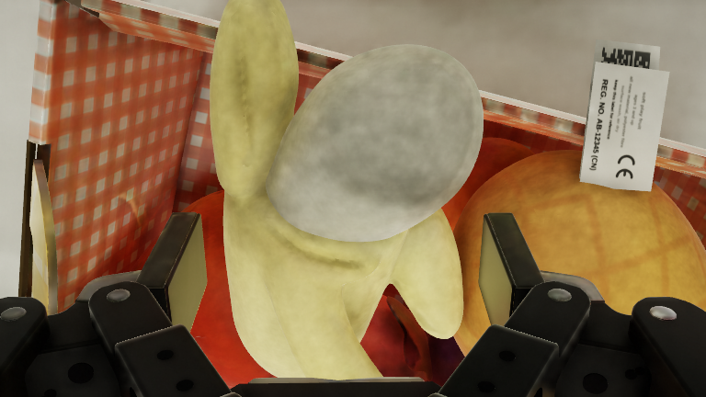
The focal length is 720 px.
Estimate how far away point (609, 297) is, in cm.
19.9
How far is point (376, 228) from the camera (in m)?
0.18
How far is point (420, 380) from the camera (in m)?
0.12
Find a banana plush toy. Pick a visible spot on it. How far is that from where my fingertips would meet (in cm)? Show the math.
Where the fingertips would meet: pixel (343, 233), depth ≈ 19.2 cm
Banana plush toy: pixel (368, 133), depth ≈ 16.7 cm
Forward = object depth − fingertip depth = 16.7 − 19.2 = -2.5 cm
Right of the fingertips ≈ 0.6 cm
Down from the fingertips ≈ -2.4 cm
Distance = √(forward² + right² + down²) = √((-2.5)² + 0.6² + (-2.4)²) = 3.5 cm
